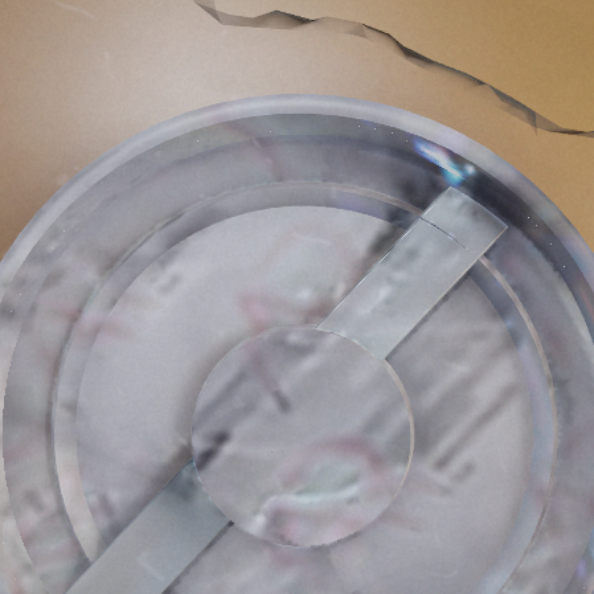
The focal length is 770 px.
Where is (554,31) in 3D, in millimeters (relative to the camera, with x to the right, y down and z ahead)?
(56, -58, 173)

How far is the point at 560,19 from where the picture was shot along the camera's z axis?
6.80 inches

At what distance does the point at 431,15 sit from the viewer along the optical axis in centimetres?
17.2

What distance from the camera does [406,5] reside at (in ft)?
0.563

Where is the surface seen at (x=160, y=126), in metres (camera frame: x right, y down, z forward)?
(-0.019, -0.024, 0.110)

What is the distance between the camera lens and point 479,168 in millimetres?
110

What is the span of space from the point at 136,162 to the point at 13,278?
0.080 feet

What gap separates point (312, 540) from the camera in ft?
0.379

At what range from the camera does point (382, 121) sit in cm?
11.0

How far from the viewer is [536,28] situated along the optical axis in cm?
17.3

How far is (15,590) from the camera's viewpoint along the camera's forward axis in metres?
0.110

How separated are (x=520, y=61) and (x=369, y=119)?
77 mm

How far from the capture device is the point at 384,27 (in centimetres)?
17.1

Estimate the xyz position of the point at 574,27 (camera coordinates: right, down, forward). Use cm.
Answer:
(6.0, -5.9, 17.3)

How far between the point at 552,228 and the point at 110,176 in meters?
0.063
